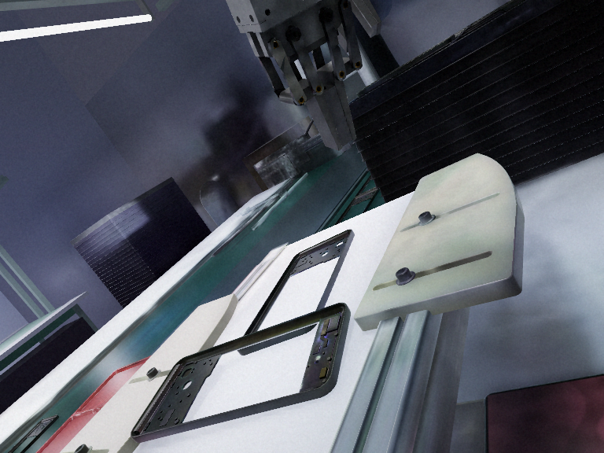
What depth would a depth sensor at the camera report for the black stacked trays @ <431, 65> in centimetres? No need to be exact. Reply in plain English. -> About 59 cm.
What depth would a depth sensor at the camera report for the cream guide plate @ <456, 252> in centimetres? No need to be exact. Reply in plain English. -> About 28 cm.
What depth would a depth sensor at the camera report for point <15, 3> in centimetres? No need to be exact. Reply in plain English. -> About 142 cm.
What depth would a depth sensor at the camera report for point <375, 31> in centimetres? No need to be exact. Reply in plain English. -> About 49 cm.
What depth would a depth sensor at the camera report for point <384, 151> in centimetres? No need to be exact. Reply in plain English. -> About 66 cm.
What depth would a depth sensor at the camera report for point <450, 197> in centimetres? No need to be exact. Reply in plain English. -> About 36 cm.
Estimate the distance from the camera to point <583, 268>. Report lengths in centimetres. No need to be exact. Reply in plain English. -> Point <583, 268> sits about 39 cm away.
Distance of point <495, 179> from the lens in centimetres? No need to be exact. Reply in plain English. -> The depth is 34 cm.
